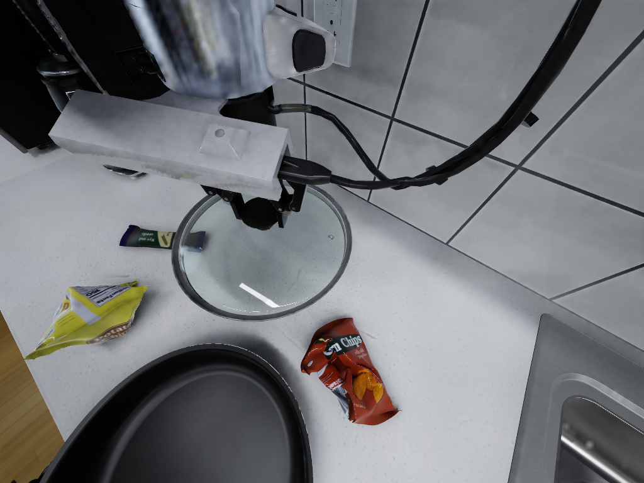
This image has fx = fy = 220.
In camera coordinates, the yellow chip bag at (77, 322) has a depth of twenty-eight centimetres.
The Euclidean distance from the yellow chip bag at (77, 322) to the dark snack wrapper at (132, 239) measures twenty centimetres.
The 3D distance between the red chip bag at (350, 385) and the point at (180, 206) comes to fifty-one centimetres.
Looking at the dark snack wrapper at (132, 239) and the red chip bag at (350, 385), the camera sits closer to the red chip bag.
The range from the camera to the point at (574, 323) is thirty-nine centimetres.
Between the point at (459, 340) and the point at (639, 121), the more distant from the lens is the point at (459, 340).
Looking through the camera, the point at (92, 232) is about forty-six centimetres away.
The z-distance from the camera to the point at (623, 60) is twenty-one centimetres.
